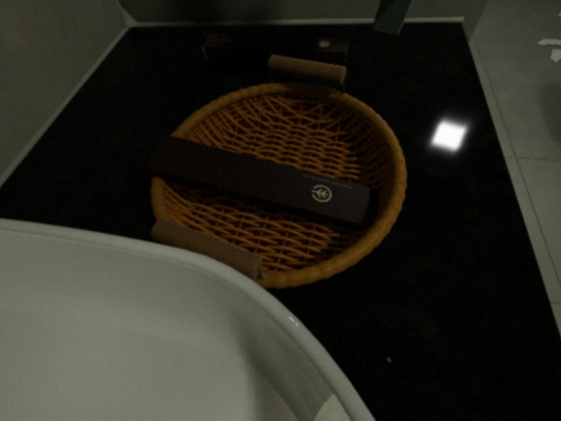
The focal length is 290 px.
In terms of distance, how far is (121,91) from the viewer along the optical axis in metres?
0.378

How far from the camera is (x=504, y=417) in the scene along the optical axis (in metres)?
0.176

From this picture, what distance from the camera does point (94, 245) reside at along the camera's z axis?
0.106m

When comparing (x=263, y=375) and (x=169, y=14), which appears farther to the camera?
(x=169, y=14)

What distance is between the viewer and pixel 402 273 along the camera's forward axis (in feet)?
0.738

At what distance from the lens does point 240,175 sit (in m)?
0.232

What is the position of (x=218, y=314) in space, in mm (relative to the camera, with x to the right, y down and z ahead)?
(-27, 45, 125)

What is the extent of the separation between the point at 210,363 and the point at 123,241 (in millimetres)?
77

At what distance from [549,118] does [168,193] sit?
1.732 meters

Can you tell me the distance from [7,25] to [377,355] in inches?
18.72

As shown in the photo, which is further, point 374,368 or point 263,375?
point 374,368

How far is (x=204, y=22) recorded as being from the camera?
45.1 cm

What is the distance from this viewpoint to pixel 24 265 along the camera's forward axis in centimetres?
13.6

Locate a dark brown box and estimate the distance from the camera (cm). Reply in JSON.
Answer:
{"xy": [229, 179], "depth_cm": 22.9}

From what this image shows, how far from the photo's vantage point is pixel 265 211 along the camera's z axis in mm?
257

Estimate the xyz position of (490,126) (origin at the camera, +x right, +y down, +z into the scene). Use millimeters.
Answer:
(213, -86, 298)

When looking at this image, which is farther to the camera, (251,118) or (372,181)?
(251,118)

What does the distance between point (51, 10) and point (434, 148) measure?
47.4cm
